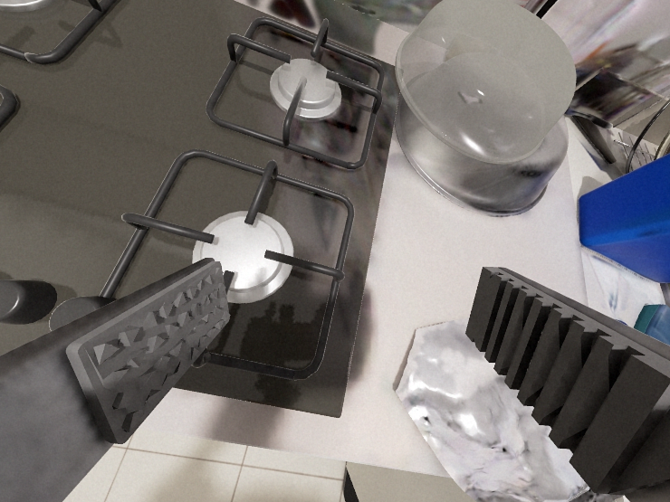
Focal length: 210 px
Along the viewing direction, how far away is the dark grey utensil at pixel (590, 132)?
about 40.6 cm
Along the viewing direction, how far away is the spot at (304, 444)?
about 18.1 cm
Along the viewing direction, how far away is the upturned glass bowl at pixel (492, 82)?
about 20.4 cm
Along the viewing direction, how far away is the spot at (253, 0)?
about 31.8 cm
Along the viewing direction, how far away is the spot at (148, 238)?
about 18.7 cm
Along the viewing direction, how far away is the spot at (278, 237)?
about 19.8 cm
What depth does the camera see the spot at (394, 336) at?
about 22.4 cm
